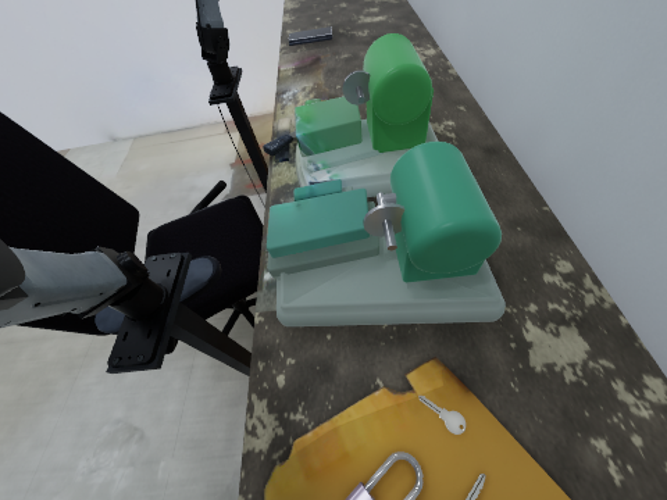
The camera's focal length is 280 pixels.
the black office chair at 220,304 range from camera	957 mm.
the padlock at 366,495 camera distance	301 mm.
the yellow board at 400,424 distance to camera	350 mm.
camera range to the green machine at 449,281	413 mm.
